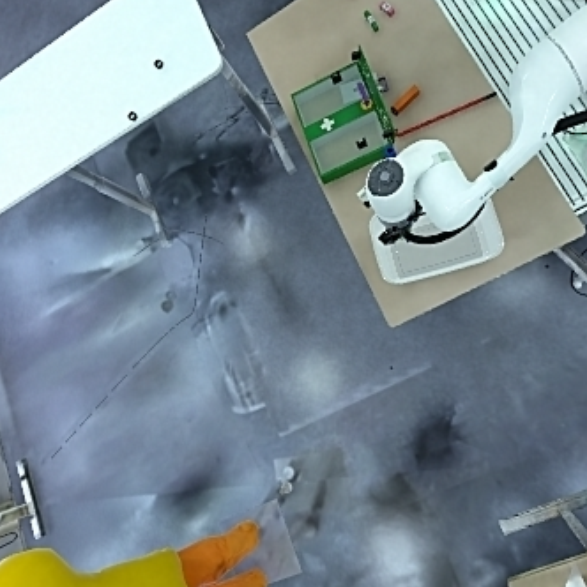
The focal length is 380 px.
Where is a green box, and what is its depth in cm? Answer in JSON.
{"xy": [326, 119], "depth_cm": 122.1}
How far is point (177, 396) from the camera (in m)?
2.272
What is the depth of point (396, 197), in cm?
70.2
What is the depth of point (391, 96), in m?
1.228
